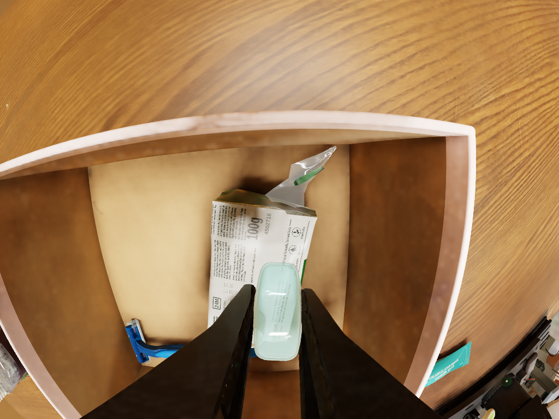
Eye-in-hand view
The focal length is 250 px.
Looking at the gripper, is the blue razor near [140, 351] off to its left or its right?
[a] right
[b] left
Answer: b
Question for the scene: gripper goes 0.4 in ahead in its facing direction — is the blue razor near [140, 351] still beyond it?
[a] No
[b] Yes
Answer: b
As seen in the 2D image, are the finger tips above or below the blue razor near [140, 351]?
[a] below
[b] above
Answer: b
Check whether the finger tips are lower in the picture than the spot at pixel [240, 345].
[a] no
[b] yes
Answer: a
